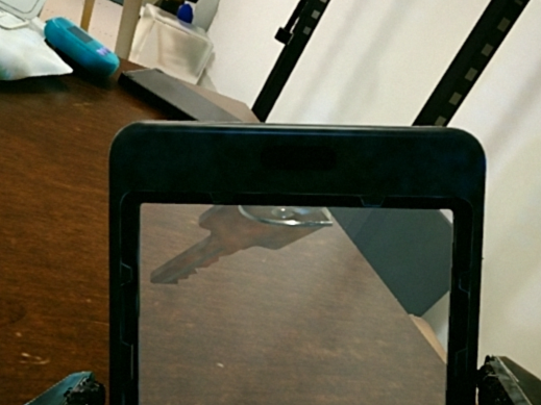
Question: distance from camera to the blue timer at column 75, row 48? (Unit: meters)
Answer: It's 0.599 meters away.

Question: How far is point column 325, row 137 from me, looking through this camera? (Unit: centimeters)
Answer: The camera is 10.7 centimeters from point column 325, row 137.

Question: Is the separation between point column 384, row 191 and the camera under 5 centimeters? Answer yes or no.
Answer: no

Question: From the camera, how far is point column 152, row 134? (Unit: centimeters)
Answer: About 10.9 centimeters.

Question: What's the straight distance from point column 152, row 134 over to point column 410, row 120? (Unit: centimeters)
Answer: 180.3 centimeters

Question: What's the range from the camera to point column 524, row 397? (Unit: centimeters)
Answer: Roughly 9.6 centimeters.

